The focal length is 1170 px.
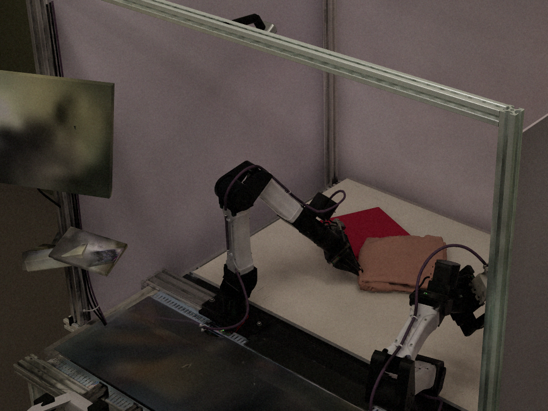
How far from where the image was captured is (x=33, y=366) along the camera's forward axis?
300.2 cm

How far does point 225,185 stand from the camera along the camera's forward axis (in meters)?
2.951

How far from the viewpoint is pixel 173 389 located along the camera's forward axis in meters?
2.891

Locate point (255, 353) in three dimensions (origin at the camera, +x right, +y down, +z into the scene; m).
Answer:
(-0.049, 0.381, 3.006)

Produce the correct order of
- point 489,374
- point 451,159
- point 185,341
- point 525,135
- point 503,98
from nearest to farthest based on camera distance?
point 525,135 → point 489,374 → point 185,341 → point 503,98 → point 451,159

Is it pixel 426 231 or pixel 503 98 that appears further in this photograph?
pixel 426 231

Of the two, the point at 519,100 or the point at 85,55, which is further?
the point at 519,100

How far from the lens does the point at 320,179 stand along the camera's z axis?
3828mm

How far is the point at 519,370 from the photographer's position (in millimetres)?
2332

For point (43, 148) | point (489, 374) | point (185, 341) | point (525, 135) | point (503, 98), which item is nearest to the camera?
point (525, 135)

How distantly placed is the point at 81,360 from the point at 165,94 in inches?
29.02

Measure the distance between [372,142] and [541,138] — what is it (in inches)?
63.73

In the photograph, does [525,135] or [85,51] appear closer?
[525,135]

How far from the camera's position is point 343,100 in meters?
3.685

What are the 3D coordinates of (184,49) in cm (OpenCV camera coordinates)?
(-24.0, -41.9, 314.1)

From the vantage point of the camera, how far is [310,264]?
335.1 cm

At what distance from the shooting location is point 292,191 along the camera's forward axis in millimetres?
3732

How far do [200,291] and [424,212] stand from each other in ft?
2.514

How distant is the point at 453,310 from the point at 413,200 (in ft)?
3.185

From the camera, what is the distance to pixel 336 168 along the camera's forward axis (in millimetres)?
3806

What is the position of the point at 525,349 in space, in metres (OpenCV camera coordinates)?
(0.500, 0.287, 2.322)

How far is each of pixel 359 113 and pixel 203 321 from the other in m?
0.911

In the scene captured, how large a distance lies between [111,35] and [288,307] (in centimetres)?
86.8
